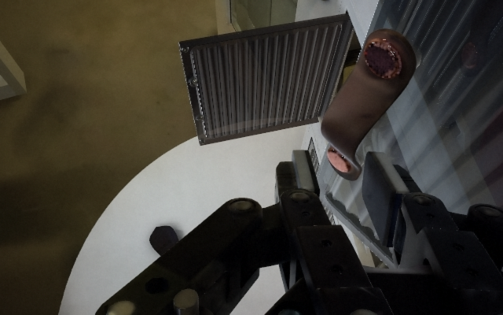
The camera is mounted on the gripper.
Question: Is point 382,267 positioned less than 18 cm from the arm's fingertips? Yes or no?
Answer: no

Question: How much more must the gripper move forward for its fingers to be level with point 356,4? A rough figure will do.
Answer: Approx. 28 cm.

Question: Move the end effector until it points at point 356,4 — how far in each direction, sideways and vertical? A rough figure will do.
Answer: Needs 7 cm right and 5 cm up to point at point 356,4.

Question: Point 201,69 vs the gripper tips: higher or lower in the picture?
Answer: In the picture, point 201,69 appears higher than the gripper tips.

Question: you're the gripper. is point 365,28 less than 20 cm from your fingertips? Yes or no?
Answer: no

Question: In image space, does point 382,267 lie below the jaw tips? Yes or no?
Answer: Yes.

